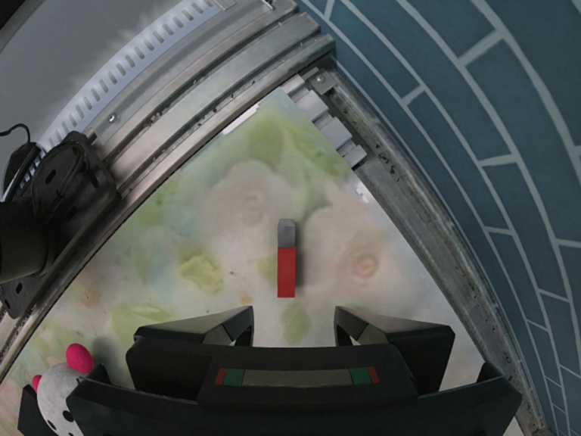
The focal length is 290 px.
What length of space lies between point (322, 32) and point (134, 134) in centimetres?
18.4

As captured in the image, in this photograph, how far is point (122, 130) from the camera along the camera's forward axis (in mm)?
204

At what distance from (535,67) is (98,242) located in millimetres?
312

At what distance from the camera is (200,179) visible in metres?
0.21

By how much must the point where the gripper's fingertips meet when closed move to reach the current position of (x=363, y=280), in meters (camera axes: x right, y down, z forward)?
(0.055, -0.004, 0.072)

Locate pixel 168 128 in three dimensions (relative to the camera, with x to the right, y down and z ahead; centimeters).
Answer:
(-9.7, -7.1, 20.6)

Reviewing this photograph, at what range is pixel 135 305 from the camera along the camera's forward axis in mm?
208

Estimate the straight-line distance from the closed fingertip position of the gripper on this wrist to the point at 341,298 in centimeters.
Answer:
8.2

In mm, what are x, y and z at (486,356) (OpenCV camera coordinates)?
(217, 154, 241)

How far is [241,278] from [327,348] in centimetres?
15.5

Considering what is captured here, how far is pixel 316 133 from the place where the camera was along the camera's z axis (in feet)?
0.68

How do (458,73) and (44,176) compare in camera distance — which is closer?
(458,73)

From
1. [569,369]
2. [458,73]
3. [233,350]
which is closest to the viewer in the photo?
[233,350]

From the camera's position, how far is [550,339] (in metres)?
0.18

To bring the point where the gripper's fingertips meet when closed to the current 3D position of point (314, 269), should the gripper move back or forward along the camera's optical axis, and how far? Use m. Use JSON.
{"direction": "forward", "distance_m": 0.069}

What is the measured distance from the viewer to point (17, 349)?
0.21 m

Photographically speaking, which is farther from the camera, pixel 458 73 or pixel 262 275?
pixel 262 275

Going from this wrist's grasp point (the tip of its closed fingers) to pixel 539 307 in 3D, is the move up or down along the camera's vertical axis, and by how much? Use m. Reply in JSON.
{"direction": "down", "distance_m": 0.028}

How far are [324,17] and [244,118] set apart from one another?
10.7 cm

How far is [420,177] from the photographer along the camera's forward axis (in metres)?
0.25

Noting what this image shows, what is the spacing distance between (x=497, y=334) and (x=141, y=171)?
0.43 meters

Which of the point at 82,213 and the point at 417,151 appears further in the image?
the point at 417,151

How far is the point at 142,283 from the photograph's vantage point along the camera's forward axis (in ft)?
0.68

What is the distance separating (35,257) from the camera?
161 mm

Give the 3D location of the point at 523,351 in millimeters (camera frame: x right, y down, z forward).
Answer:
(301, 172, 255)

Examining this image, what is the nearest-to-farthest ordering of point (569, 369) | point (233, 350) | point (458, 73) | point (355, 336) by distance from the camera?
point (233, 350) → point (355, 336) → point (458, 73) → point (569, 369)

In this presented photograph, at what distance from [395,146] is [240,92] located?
144mm
